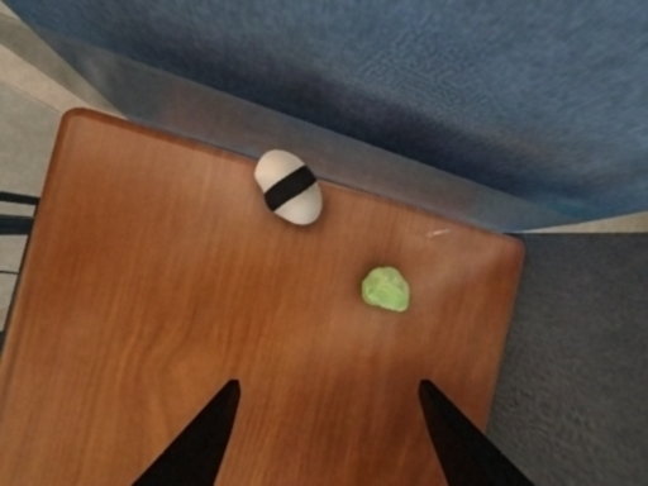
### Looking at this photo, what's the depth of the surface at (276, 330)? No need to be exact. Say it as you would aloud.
eighteen centimetres

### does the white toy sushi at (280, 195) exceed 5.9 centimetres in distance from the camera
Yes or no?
yes

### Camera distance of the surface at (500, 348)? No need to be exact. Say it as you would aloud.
twenty-three centimetres

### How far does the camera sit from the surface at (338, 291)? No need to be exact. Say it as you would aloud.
nineteen centimetres

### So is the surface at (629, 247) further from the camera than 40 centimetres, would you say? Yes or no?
no

